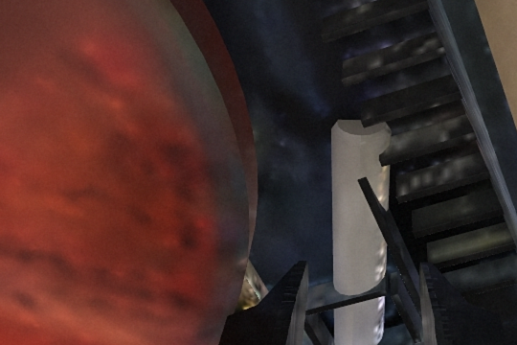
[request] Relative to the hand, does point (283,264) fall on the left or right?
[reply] Left!
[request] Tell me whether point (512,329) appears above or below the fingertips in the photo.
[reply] Point (512,329) appears below the fingertips in the photo.
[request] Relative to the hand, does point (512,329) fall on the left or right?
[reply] Right!
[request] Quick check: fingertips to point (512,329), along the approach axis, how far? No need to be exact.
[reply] 1 cm ahead.
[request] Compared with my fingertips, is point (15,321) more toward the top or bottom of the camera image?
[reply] Point (15,321) is nearer the bottom of the camera image than the fingertips.
